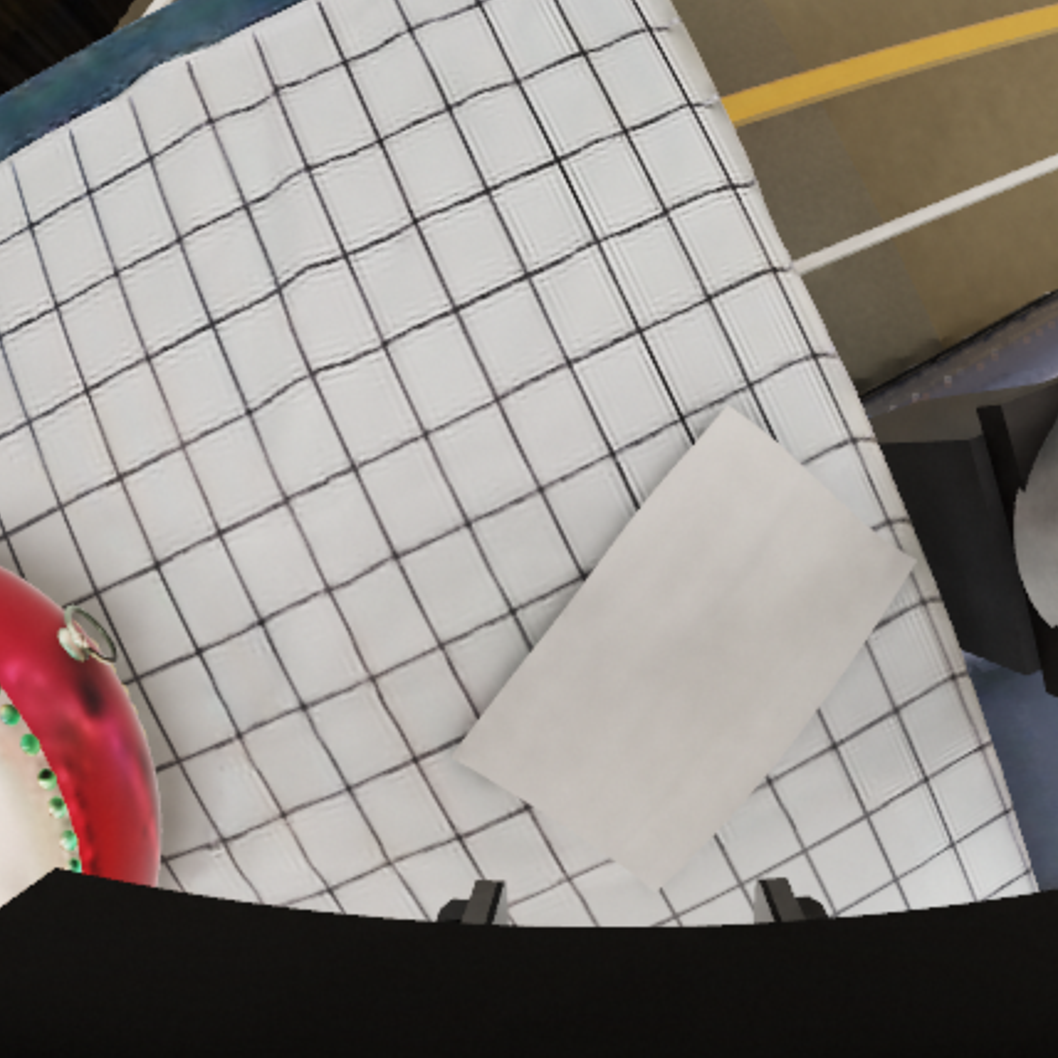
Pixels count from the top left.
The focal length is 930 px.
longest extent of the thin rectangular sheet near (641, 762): 8 inches.
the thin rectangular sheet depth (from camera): 17 inches.
